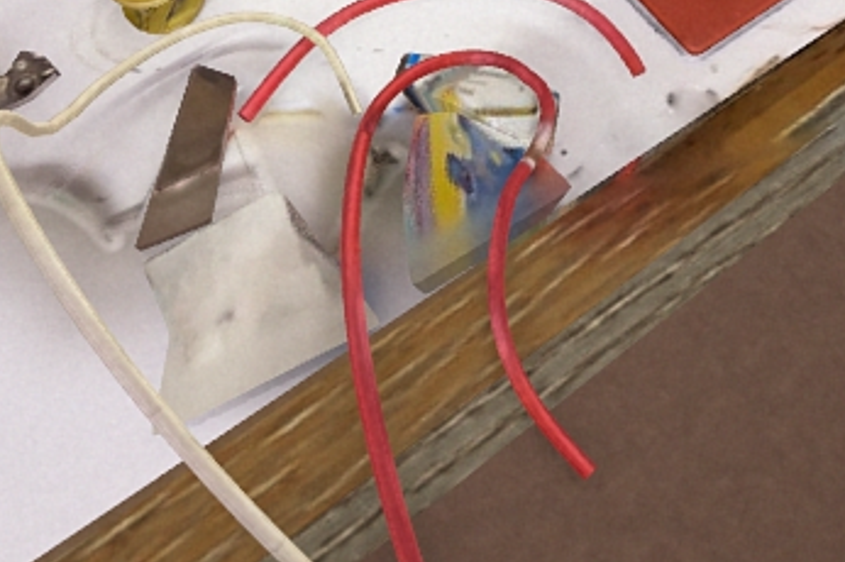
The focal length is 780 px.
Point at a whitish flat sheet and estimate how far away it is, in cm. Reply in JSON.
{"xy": [260, 321], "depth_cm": 23.9}
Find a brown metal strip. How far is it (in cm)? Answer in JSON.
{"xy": [208, 91], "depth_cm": 27.0}
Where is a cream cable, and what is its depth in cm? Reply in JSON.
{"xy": [89, 331], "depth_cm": 13.9}
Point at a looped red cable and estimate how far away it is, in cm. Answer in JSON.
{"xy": [531, 401], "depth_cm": 21.0}
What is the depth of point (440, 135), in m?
0.250
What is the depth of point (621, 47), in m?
0.275
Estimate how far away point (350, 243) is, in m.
0.196
